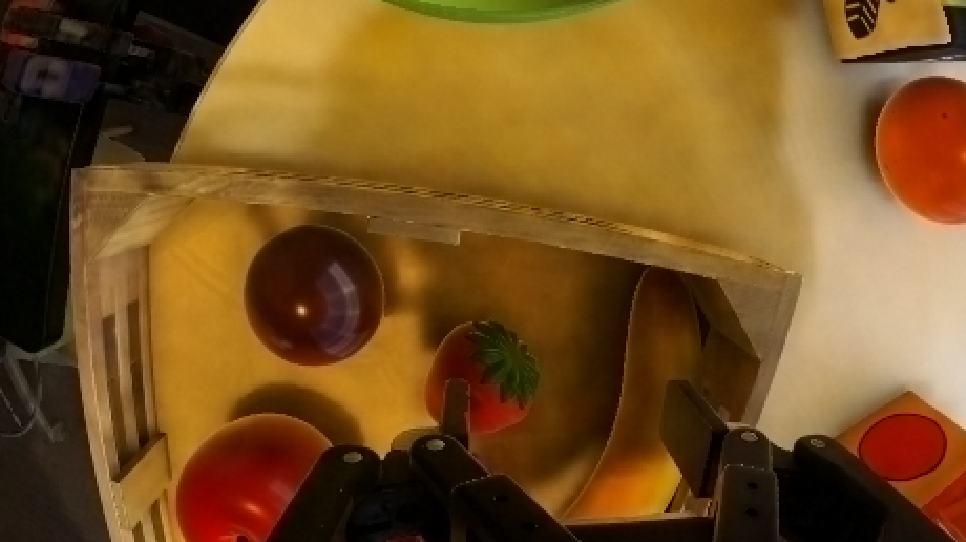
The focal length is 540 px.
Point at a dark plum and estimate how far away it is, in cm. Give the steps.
Position in the image: (330, 316)
Edge pixels: (313, 224), (313, 365)
Span in the image = 365 − 224 = 141 px
Actual span ≈ 5.1 cm
Distance = focal length × actual span / span in the image = 540 × 5.1 / 141 = 19.5 cm
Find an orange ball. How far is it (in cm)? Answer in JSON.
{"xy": [958, 164], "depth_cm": 14.7}
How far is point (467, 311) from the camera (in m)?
0.228
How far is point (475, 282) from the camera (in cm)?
22.3
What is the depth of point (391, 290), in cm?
22.4
